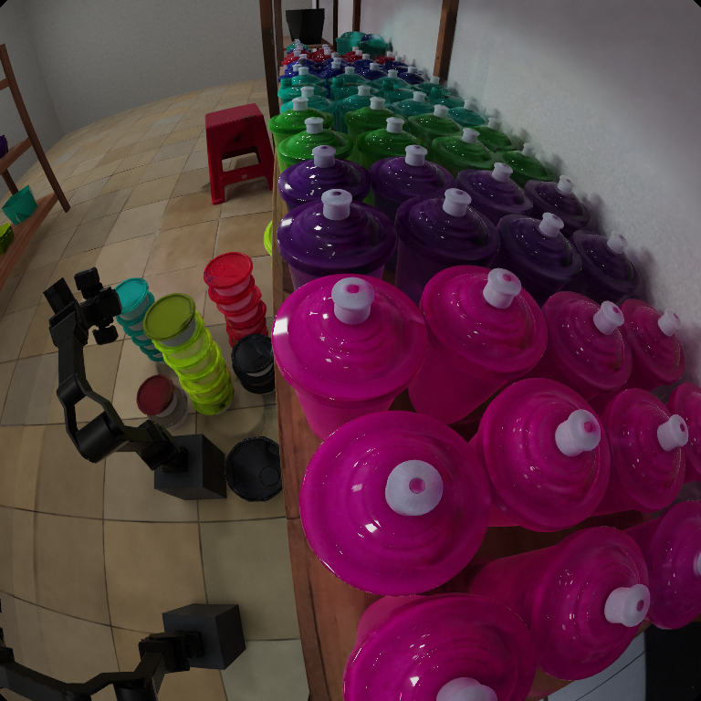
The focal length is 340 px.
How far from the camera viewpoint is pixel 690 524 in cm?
12.4

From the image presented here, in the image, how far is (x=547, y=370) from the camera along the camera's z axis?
0.769 ft

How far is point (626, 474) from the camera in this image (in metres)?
0.157

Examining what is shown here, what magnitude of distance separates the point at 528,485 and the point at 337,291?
146mm

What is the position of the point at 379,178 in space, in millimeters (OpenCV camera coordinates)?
(30, -180, 321)

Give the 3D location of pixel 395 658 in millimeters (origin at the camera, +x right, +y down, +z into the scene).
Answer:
(20, 136, 104)

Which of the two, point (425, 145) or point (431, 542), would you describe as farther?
point (425, 145)

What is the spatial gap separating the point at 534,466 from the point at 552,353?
0.101 m

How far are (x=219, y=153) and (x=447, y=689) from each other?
192.7 cm

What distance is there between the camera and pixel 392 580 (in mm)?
130

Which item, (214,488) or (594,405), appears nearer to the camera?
(594,405)

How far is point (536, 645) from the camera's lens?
0.107 metres

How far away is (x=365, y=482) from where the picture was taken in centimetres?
14.4

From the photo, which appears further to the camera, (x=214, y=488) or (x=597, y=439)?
(x=214, y=488)

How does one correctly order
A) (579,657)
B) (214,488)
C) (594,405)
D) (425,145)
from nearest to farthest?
(579,657) < (594,405) < (425,145) < (214,488)

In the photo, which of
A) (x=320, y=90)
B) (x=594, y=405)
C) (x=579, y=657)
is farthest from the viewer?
(x=320, y=90)

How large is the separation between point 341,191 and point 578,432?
22.2cm

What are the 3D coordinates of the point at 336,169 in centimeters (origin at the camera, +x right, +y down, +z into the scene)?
(-1.4, -17.8, 29.9)

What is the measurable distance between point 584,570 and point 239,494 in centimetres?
85.6

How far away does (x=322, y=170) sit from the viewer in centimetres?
29.7

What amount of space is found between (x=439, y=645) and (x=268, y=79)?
88.8 centimetres

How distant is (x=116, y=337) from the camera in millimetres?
682

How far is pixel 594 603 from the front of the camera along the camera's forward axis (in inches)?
4.15
